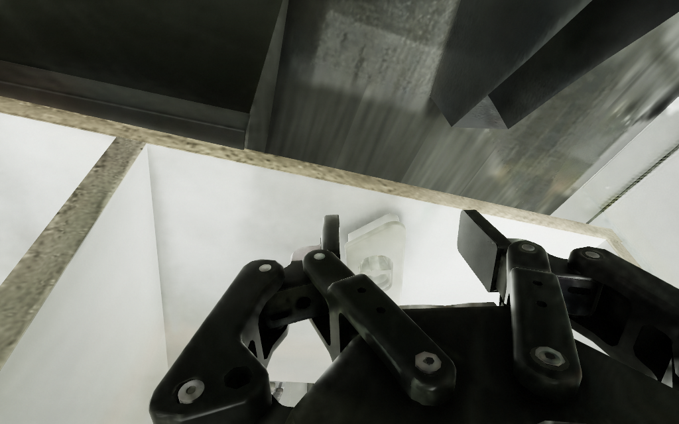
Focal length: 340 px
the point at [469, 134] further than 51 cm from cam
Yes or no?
Yes.
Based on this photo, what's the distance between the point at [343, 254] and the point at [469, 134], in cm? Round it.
About 68 cm.
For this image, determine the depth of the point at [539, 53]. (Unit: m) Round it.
About 0.52 m.
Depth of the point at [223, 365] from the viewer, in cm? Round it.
About 8 cm.
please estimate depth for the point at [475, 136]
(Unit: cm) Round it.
About 80 cm.
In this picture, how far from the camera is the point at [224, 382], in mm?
About 72 mm.
